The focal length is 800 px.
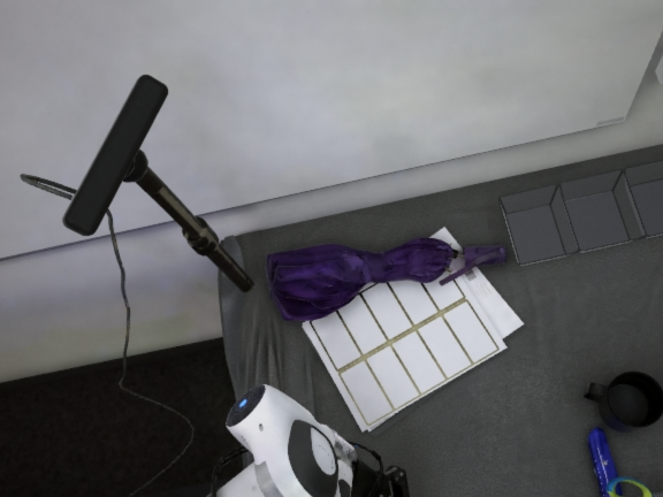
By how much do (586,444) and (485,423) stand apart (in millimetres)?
160

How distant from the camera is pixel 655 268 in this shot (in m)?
1.340

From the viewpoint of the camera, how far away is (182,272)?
1589mm

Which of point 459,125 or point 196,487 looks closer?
point 459,125

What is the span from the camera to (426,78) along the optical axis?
1.075 metres

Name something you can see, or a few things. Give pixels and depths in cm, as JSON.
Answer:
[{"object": "black mug", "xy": [638, 394], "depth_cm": 125.0}, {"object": "white sheets", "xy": [388, 327], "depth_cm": 136.4}, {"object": "blue utility knife", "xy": [601, 459], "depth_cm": 123.9}, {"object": "clear plastic tray", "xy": [602, 213], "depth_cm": 138.3}]

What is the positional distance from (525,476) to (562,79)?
61.5 centimetres

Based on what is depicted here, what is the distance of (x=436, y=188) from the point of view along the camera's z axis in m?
1.423

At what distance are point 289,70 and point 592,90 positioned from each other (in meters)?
0.476

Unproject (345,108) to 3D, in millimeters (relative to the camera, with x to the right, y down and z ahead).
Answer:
(20, -195, 1111)

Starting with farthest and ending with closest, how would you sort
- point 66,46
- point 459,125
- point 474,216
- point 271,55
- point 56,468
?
point 56,468
point 474,216
point 459,125
point 271,55
point 66,46

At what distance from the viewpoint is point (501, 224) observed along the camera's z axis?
1403 millimetres

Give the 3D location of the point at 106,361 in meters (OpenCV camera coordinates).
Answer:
(-0.588, 0.296, 2.082)

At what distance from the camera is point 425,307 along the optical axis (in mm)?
1367

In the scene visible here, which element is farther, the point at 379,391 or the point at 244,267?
the point at 244,267

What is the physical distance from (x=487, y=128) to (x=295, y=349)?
494 mm

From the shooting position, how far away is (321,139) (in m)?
1.181

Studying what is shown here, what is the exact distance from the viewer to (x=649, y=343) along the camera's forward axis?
4.270ft
